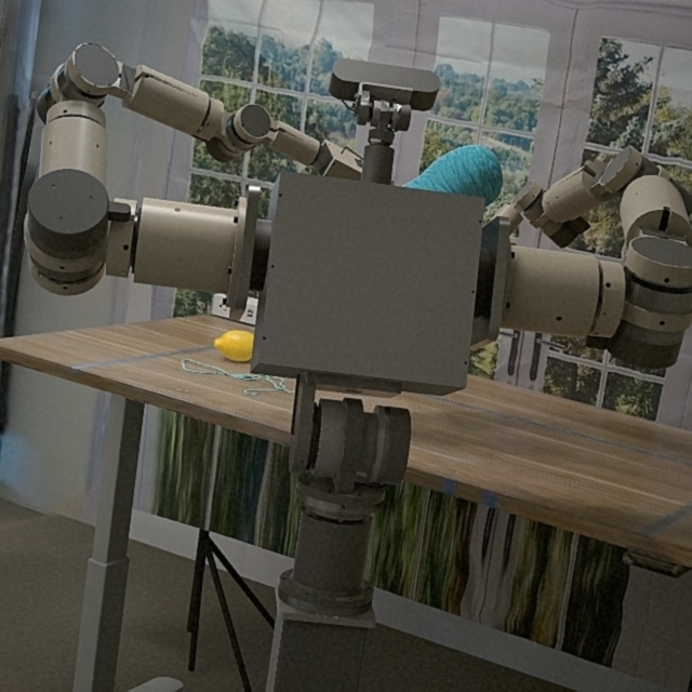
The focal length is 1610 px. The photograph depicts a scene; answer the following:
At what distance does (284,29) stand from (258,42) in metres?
0.071

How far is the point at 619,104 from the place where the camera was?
2986 mm

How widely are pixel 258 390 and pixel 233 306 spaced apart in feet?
1.893

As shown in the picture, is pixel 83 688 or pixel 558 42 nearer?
pixel 558 42

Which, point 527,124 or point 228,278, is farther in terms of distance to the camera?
point 527,124

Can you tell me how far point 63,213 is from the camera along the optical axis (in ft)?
7.050

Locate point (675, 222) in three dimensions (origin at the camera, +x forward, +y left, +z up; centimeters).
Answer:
(234.8, -48.0, 18.1)

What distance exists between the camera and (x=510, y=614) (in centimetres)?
322.2

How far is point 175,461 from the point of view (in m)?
3.609

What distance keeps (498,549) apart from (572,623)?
20.5 cm

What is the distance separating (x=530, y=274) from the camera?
2.243 meters

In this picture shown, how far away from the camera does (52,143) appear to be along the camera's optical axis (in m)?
2.331

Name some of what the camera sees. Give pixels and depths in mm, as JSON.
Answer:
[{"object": "yellow lemon", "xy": [241, 344], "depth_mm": 2983}, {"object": "loose yarn", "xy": [248, 376], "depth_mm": 2874}]

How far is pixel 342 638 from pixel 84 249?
64.4 cm

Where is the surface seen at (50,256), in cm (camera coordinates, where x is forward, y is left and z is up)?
(218.7, 40.2, 12.1)

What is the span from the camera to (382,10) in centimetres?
320.9

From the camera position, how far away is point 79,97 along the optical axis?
2388mm
